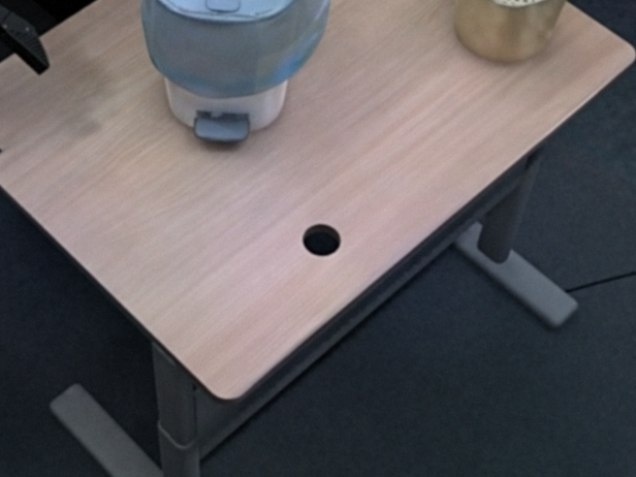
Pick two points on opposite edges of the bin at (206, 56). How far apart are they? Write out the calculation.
Real span ≈ 23.5 cm
Edge pixels: (143, 29), (329, 4)
Apparent span = √((329 − 143)² + (29 − 4)²) = 188 px
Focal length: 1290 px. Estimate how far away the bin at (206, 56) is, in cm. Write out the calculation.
Distance = focal length × real span ÷ apparent span = 1290 × 23.5 ÷ 188 = 161.2 cm
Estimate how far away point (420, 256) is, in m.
2.008
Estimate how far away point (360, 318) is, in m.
1.987
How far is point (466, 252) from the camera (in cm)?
237.5
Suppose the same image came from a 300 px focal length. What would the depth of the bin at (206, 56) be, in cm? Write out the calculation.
Distance = focal length × real span ÷ apparent span = 300 × 23.5 ÷ 188 = 37.5 cm
